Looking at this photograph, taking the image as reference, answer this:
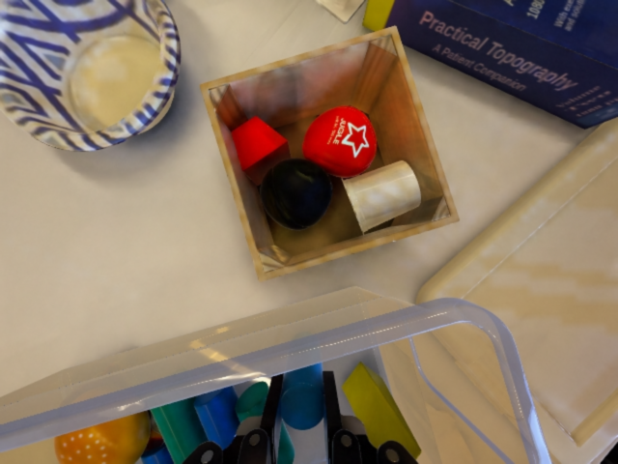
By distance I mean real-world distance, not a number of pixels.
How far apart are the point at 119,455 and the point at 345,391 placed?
0.595ft

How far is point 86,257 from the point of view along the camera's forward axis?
17.7cm

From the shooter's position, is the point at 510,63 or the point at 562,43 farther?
the point at 510,63

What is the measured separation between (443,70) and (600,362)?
1.004 feet

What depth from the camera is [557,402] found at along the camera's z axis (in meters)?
0.166

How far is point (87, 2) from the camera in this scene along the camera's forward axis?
0.158 meters

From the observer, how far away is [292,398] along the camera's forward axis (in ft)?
0.368

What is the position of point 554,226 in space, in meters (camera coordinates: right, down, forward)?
(0.226, -0.005, 0.171)

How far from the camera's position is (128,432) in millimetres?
145

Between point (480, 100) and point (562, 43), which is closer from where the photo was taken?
point (562, 43)

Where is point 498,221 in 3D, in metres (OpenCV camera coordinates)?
(0.178, -0.010, 0.174)

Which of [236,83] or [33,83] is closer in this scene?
[236,83]

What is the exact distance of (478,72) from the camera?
17.5cm

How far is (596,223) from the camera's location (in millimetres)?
171

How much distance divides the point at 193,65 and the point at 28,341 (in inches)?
12.07

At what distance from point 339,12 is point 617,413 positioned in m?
0.442

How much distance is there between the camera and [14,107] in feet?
0.465
